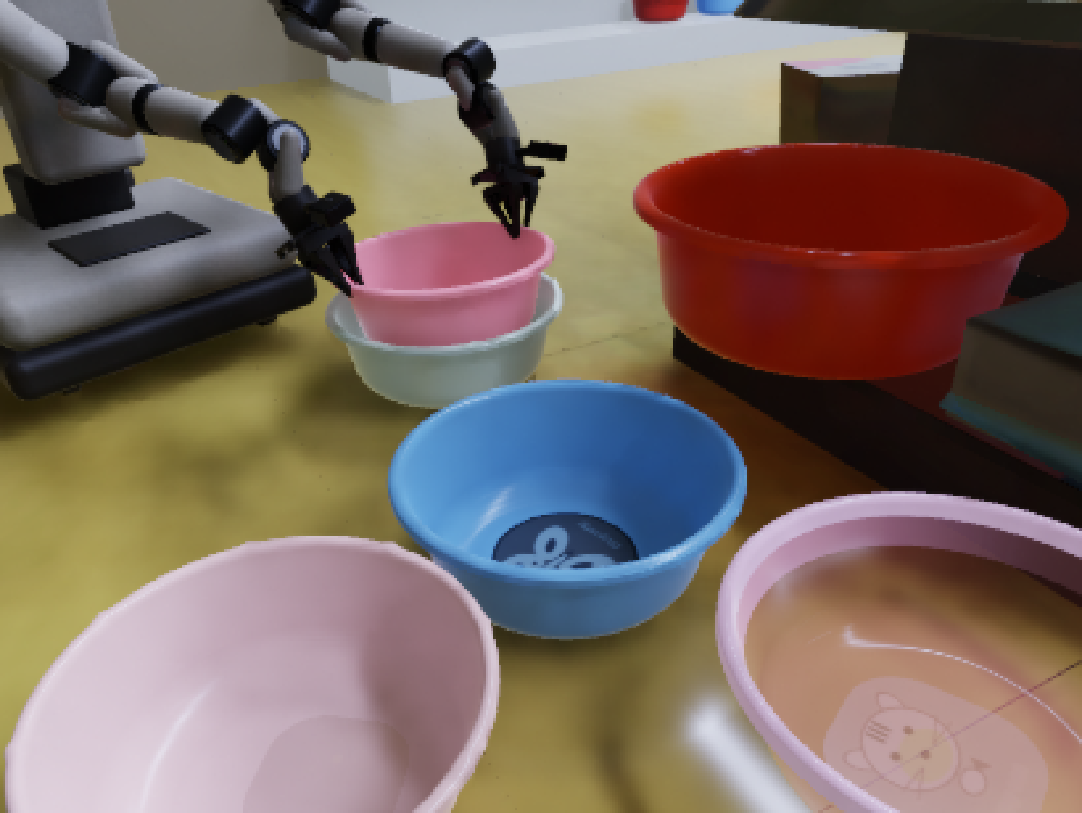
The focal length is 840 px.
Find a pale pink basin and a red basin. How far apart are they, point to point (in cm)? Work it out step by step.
Pale pink basin: pixel (328, 774), depth ≈ 68.7 cm
Red basin: pixel (748, 273), depth ≈ 90.3 cm
Offset across the image ≈ 61.1 cm
Depth offset = 90.3 - 68.7 = 21.6 cm
Straight-line distance = sqrt(offset across the image^2 + depth offset^2) = sqrt(61.1^2 + 21.6^2) = 64.8 cm
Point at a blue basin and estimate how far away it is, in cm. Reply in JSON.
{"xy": [608, 473], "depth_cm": 99.1}
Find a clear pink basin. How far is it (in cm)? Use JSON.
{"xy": [1049, 772], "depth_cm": 65.3}
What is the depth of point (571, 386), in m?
0.969
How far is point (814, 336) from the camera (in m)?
0.908
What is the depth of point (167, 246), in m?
1.248
